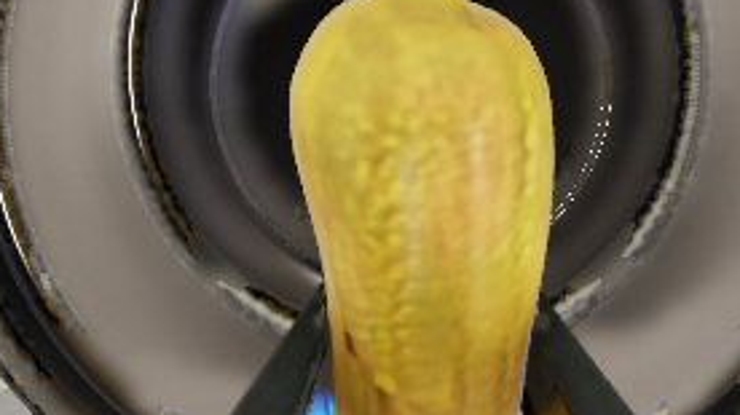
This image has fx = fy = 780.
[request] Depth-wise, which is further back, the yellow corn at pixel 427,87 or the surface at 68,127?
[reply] the surface at 68,127
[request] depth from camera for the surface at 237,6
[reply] 25.4 centimetres
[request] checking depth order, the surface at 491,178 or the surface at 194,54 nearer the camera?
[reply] the surface at 491,178
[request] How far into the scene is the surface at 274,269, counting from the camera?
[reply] 28.5 centimetres
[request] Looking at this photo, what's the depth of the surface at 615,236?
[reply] 27.5 centimetres
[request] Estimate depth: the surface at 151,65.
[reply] 26.3 centimetres
